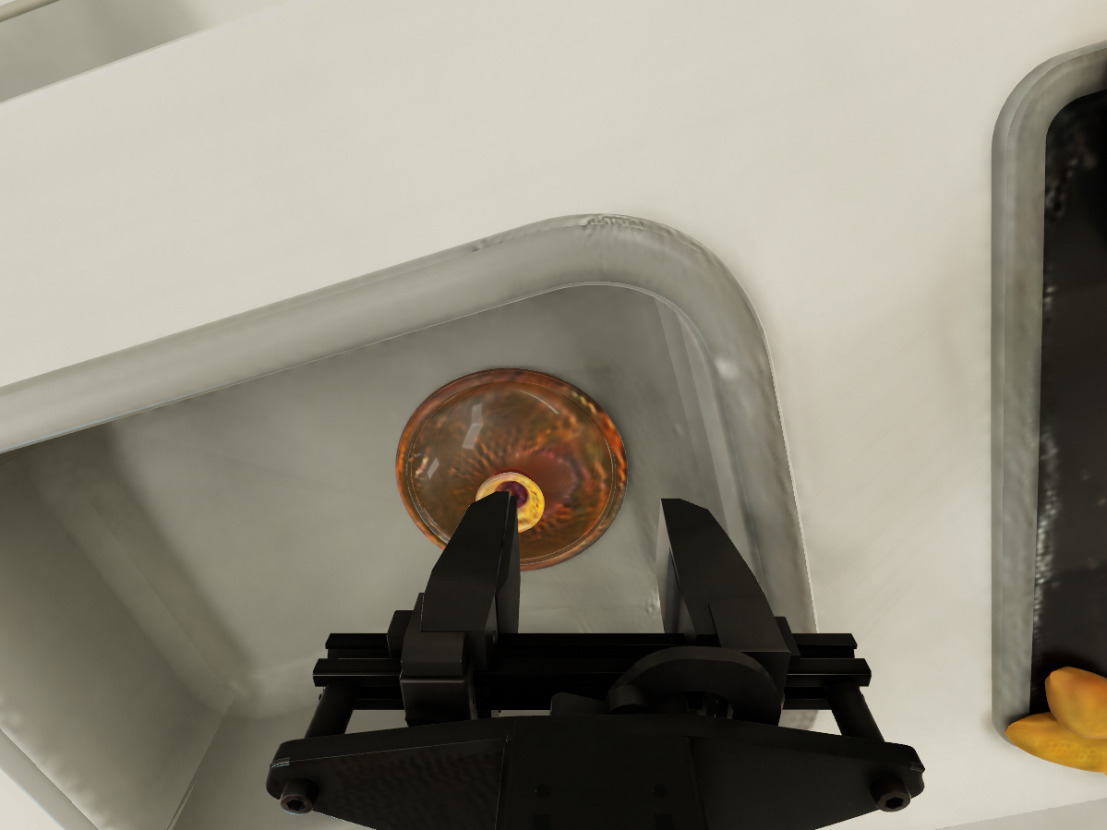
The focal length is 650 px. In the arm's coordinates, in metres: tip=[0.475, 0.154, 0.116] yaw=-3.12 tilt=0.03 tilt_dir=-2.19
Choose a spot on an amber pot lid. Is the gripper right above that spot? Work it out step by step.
Amber pot lid: at (457, 451)
Where the gripper would land: (581, 420)
Gap right in the image ≈ -0.042 m
Gap up in the image ≈ -0.010 m
Image right, in the arm's axes = (cos(yaw), sin(yaw)) = (cos(-3.12), sin(-3.12)) = (-1.000, -0.022)
Image up, in the arm's axes = (-sin(yaw), cos(yaw)) = (0.022, -1.000)
Move = gap right * image right + gap up * image up = -0.042 * (-1.000, -0.022) + (-0.010) * (0.022, -1.000) = (0.042, 0.011) m
New position = tip + move = (0.475, 0.154) + (0.042, 0.011) = (0.517, 0.165) m
Distance to move = sqrt(0.042^2 + 0.011^2) = 0.043 m
Lined up (within 0.02 m)? 0.043 >= 0.02, so no
